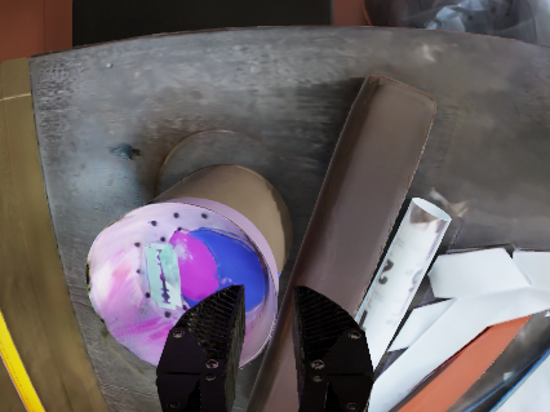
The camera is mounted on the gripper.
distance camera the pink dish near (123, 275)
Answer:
About 0.246 metres.
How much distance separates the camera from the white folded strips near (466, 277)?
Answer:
About 0.267 metres.
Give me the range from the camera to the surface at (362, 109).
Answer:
About 0.229 metres.
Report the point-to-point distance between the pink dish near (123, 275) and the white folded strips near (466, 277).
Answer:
About 0.221 metres.
